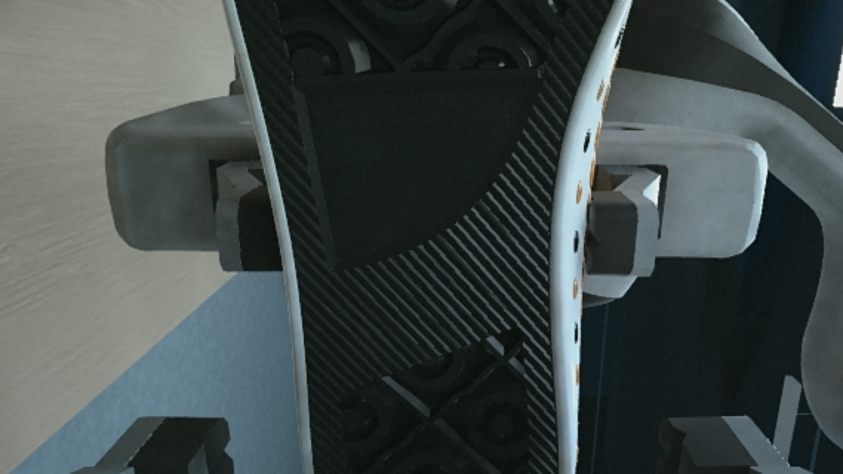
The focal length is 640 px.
Query: What planar move lines the claw up with the surface at 501,129, no forward motion? Reply in plain English.
Result: Move 0.011 metres right and 0.056 metres up to align with the surface at 501,129.
Query: Please report the distance between the lens and the surface at 501,129. Reply in plain English.
Result: 0.121 metres.
